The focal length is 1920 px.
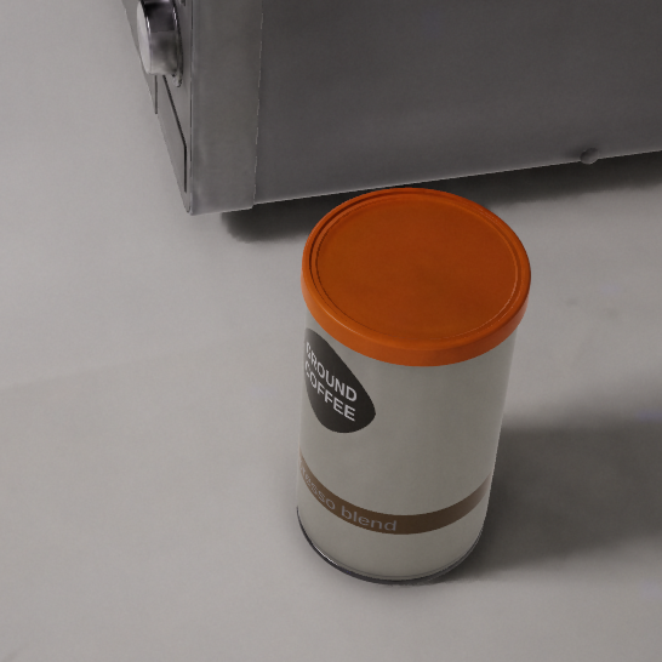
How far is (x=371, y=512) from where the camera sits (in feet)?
2.21

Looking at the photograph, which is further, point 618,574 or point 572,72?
point 572,72

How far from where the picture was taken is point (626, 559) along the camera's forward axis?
0.72 meters

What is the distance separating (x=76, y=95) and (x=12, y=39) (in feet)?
0.17

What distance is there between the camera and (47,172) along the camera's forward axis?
2.794 feet

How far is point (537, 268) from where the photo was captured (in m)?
0.82

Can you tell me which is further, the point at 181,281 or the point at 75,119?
the point at 75,119

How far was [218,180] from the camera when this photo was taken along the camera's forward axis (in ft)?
2.59

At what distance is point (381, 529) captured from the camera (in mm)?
681

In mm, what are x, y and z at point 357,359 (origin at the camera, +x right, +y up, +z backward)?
(8, -9, -623)

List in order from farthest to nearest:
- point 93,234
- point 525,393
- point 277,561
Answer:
point 93,234 > point 525,393 > point 277,561

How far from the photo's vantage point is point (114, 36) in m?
0.92

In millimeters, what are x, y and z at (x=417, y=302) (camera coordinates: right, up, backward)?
(28, 9, -624)

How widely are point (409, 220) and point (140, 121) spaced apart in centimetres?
26.1

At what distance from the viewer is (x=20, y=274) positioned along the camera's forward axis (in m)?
0.81

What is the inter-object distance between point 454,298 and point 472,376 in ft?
0.09

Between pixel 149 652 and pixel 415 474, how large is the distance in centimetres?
11.7

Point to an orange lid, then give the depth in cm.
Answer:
(448,284), 63.0 cm
